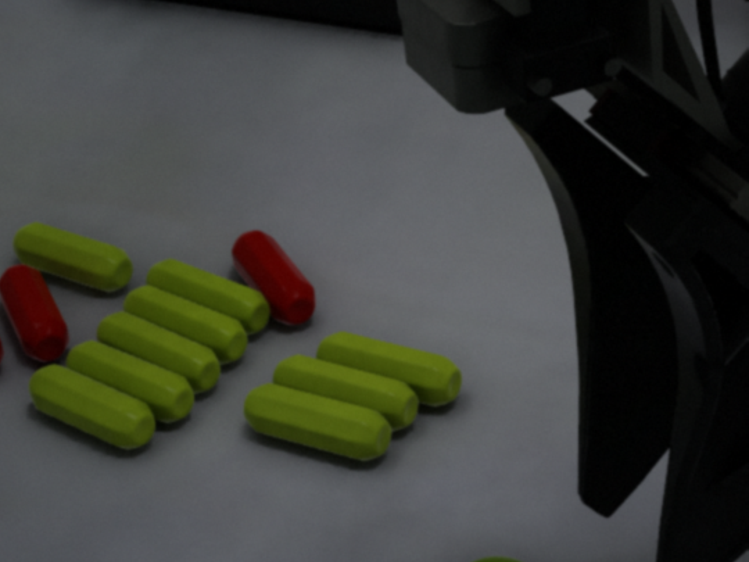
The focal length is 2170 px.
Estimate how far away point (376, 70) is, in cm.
93.8
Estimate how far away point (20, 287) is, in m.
0.81
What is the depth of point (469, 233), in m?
0.83
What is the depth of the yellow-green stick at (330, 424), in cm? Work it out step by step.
True size ≈ 5.3 cm
Endpoints: (244, 401), (389, 441)
Size in pixels = √((389 - 244)² + (441 - 401)²) = 150 px
Distance = focal length × true size / size in pixels = 2170 × 5.3 / 150 = 76.7 cm
